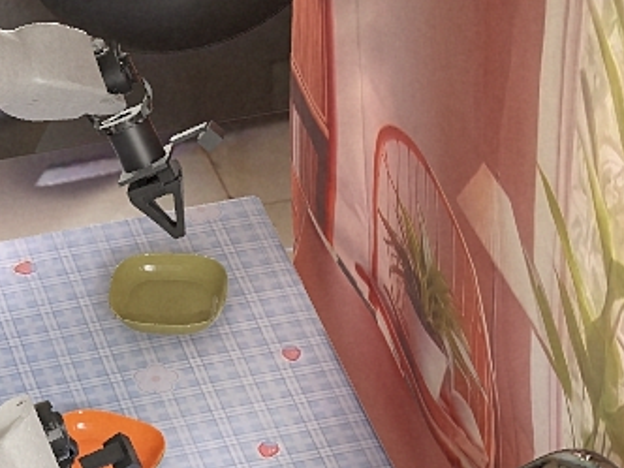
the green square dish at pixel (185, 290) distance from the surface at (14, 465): 86 cm
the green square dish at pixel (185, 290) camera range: 440 cm
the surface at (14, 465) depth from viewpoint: 357 cm
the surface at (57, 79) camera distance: 423 cm
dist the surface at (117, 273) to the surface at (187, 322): 11 cm
